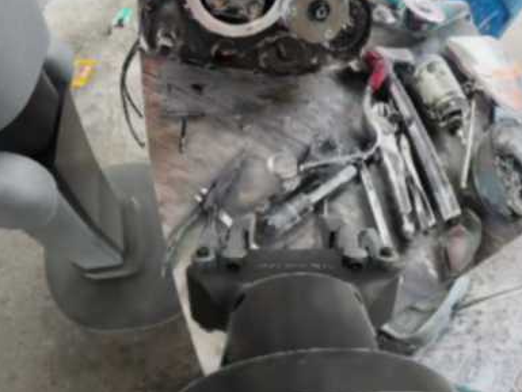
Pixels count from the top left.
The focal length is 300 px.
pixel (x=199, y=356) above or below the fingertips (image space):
below
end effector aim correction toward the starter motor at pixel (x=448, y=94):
27 centimeters right; 13 centimeters up
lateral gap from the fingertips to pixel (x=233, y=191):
6 centimeters left
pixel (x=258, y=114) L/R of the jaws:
left
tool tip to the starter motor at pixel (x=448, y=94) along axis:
21 centimeters
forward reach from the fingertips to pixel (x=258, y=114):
22 centimeters
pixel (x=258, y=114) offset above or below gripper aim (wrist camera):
9 centimeters up
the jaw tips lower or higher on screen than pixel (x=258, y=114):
lower
